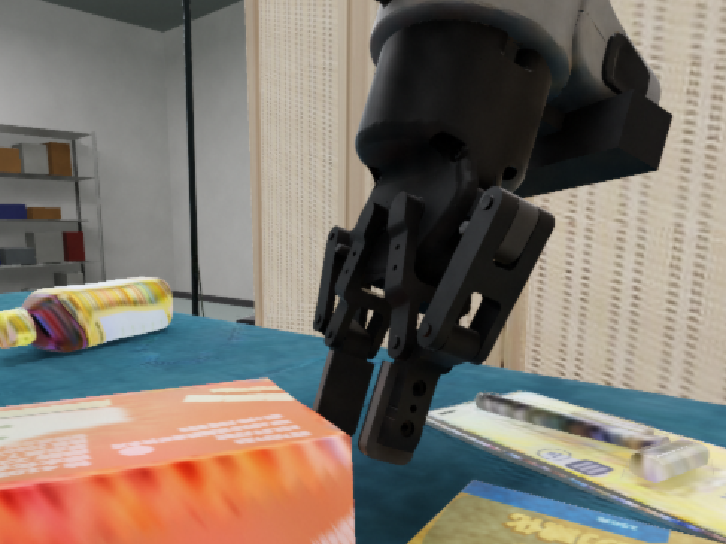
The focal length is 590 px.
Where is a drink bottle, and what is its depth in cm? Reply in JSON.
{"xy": [75, 318], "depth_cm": 56.0}
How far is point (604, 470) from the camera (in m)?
0.282
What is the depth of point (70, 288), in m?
0.575
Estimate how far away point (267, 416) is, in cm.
22.7
